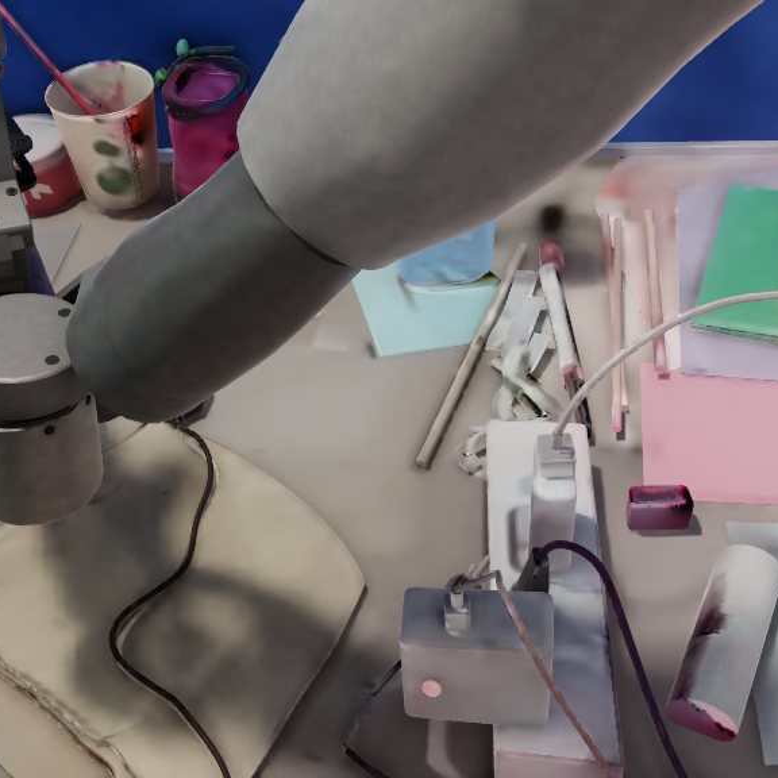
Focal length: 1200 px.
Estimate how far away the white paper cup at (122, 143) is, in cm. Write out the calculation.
Physical size ≈ 10.3 cm
Edges: (88, 63), (146, 200)
Size in the image = sqrt((146 - 88)^2 + (200 - 63)^2) = 149 px
Distance = focal length * physical size / size in the image = 1200 * 10.3 / 149 = 83.0 cm
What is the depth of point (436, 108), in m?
0.337
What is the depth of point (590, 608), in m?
0.550
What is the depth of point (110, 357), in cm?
43.2
